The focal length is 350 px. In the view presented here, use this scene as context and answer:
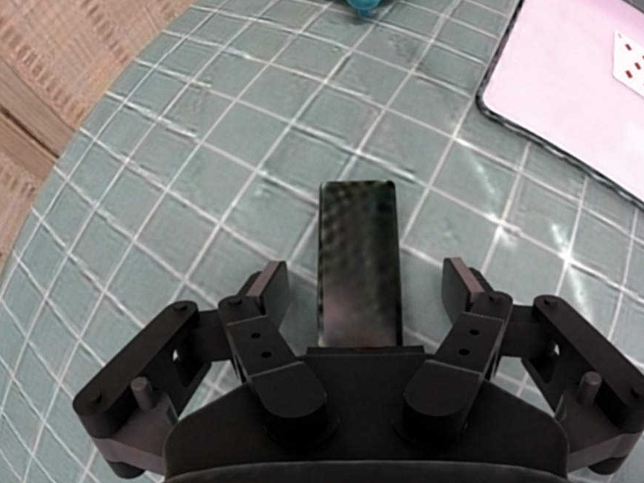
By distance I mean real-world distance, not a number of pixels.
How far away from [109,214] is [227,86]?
122 mm

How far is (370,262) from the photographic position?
0.144m

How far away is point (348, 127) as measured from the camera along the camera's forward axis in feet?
0.673

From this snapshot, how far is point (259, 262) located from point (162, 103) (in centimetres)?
15.0

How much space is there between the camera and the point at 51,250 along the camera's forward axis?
0.678 ft

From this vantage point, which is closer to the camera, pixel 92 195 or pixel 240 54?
pixel 92 195

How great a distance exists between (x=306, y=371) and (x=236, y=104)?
20.1cm

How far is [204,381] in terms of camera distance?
6.74 inches

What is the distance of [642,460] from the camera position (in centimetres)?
12.0

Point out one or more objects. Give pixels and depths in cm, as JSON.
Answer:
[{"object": "whiteboard", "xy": [567, 82], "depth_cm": 19.5}, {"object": "playing card", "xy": [628, 56], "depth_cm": 19.6}, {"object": "black rectangular container", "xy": [353, 280], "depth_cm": 14.3}]

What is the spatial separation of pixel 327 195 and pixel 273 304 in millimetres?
55

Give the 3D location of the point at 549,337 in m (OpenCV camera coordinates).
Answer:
(0.072, 0.033, 0.093)

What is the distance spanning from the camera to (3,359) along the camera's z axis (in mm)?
187

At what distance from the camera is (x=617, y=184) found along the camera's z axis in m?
0.168

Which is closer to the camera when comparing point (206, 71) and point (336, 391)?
point (336, 391)

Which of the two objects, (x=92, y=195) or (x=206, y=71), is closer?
(x=92, y=195)

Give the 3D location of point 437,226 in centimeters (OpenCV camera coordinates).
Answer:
(6.2, -0.8, 18.1)

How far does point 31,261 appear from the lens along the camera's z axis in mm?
207
